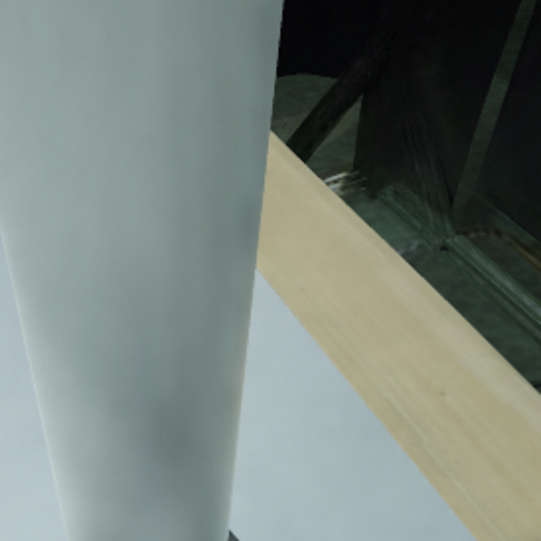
1. in the picture how much farther away the surface at (338, 340) is than the surface at (510, 526)
approximately 3.4 inches
2. in the picture how much farther away the surface at (466, 453) is than the surface at (22, 253)
approximately 12.8 inches
3. in the picture how much farther away the surface at (182, 526) is than the surface at (141, 168)
approximately 1.0 inches
4. distance camera the surface at (182, 401)
approximately 2.4 inches
